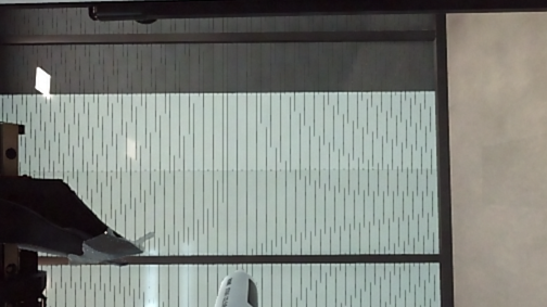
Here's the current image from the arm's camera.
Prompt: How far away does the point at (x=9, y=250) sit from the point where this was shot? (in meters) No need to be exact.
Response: 0.24

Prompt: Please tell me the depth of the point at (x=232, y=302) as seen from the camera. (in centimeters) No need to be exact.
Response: 14

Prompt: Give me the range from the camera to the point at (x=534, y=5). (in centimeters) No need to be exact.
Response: 74

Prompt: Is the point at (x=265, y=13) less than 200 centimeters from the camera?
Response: yes

